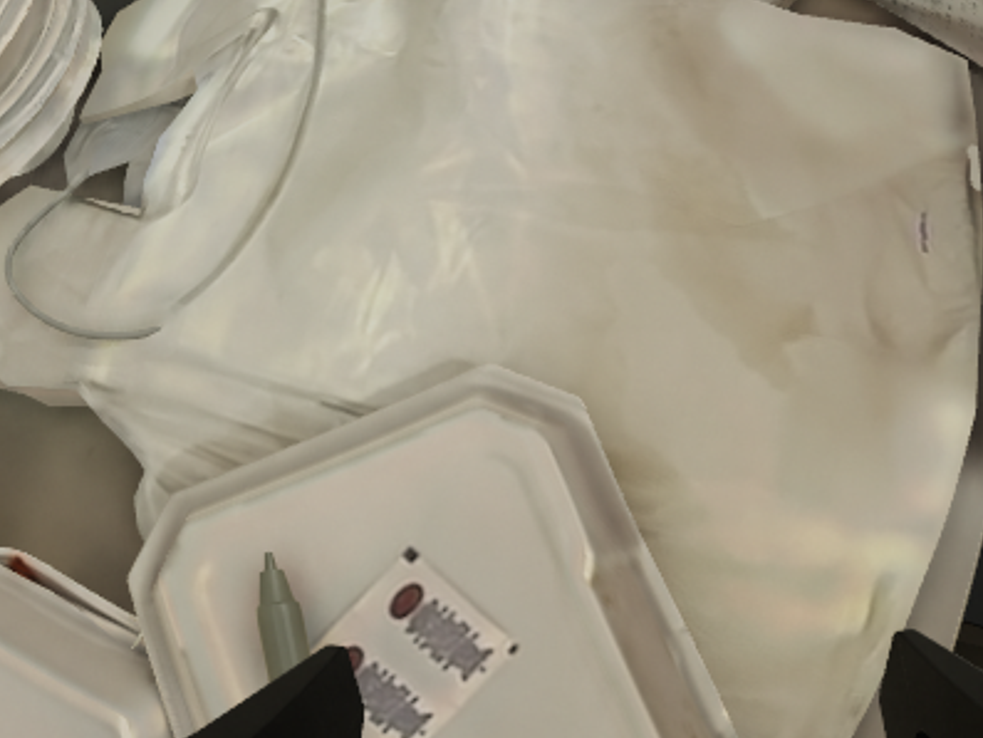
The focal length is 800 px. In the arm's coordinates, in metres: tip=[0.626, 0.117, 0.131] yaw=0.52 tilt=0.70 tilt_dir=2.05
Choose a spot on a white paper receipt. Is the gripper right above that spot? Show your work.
White paper receipt: at (934, 3)
Going straight down, the gripper lands at: (608, 648)
Offset right in the image ≈ 0.183 m
Offset up in the image ≈ 0.296 m
Image right, in the arm's axes = (cos(yaw), sin(yaw)) = (cos(0.52), sin(0.52)) = (0.868, 0.497)
Image up, in the arm's axes = (-sin(yaw), cos(yaw)) = (-0.497, 0.868)
Move = offset right * image right + offset up * image up = 0.183 * (0.868, 0.497) + 0.296 * (-0.497, 0.868) = (0.012, 0.348) m
New position = tip + move = (0.626, 0.117) + (0.012, 0.348) = (0.638, 0.465) m
Length of the move = sqrt(0.012^2 + 0.348^2) = 0.348 m
Lined up (within 0.02 m)? 0.348 >= 0.02, so no
